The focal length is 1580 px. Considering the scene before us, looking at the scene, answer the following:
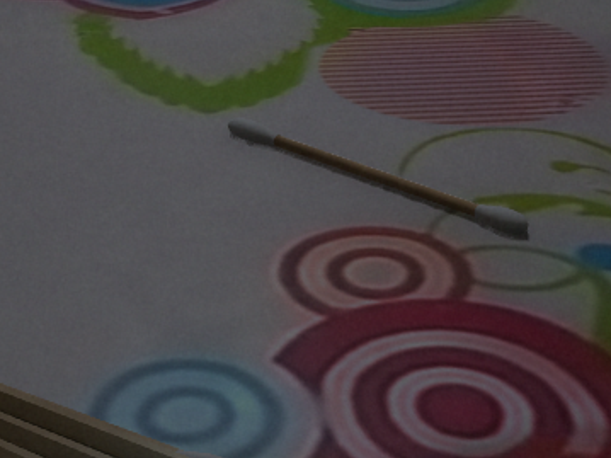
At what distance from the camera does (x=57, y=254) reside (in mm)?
254

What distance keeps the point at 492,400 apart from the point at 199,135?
0.330 feet

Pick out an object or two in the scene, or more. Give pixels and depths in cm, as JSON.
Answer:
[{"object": "cotton swab", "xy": [257, 130], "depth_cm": 29.2}]

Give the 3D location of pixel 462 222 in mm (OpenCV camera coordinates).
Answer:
(26, -1, 264)

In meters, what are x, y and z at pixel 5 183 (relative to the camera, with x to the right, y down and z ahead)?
(-0.053, -0.008, 0.277)

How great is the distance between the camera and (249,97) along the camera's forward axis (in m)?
0.31

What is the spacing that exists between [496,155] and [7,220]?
0.09 meters

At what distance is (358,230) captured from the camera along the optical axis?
0.858 ft

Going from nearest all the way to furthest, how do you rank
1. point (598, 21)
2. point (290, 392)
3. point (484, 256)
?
point (290, 392)
point (484, 256)
point (598, 21)

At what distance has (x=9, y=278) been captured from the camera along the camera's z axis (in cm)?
24.7

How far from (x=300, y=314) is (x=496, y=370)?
32 mm

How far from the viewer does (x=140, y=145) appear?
29.2 cm

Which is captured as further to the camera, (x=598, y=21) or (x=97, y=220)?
(x=598, y=21)

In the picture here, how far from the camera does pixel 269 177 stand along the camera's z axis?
28.0cm

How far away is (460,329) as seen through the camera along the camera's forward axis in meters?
0.23

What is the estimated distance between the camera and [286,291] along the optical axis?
24.3cm
